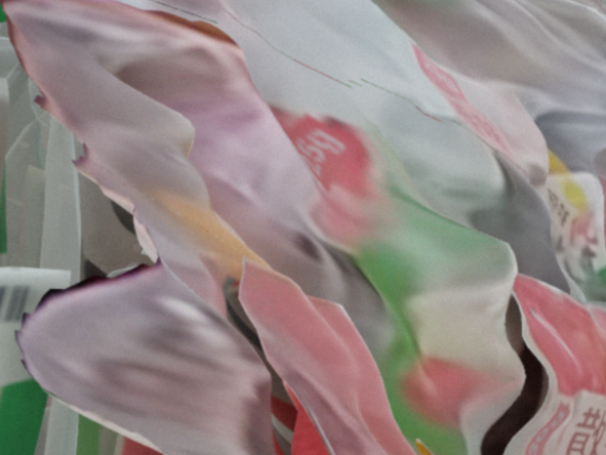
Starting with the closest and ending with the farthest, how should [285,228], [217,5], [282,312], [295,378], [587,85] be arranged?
[295,378] < [282,312] < [285,228] < [217,5] < [587,85]

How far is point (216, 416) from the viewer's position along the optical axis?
30.6 centimetres

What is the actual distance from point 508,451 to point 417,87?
13.0 cm

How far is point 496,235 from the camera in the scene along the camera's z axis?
1.604 feet

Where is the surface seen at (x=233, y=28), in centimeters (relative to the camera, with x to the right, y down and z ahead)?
(-2.3, -6.5, 46.7)

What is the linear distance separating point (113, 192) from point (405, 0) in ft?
0.768

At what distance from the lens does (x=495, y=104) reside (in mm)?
542

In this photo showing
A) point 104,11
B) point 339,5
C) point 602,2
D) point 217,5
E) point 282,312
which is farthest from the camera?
point 602,2

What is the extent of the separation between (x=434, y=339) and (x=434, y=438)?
32 millimetres

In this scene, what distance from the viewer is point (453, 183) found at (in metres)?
0.491

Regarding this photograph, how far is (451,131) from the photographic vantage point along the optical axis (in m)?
0.491

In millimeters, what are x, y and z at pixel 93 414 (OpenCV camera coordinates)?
(-41, 37, 282)

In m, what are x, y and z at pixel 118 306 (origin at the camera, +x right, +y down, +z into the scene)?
(-0.040, 0.017, 0.314)

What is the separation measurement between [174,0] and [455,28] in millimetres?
131

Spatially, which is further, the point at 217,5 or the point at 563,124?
the point at 563,124

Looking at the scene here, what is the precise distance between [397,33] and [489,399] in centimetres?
13.9

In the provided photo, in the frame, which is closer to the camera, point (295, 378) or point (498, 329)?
point (295, 378)

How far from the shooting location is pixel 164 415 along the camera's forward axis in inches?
11.81

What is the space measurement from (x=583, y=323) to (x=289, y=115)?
0.121 meters

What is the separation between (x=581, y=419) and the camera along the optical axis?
465 millimetres

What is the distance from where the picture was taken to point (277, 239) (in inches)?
17.01

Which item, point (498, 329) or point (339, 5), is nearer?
point (498, 329)

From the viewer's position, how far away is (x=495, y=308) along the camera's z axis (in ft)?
1.491
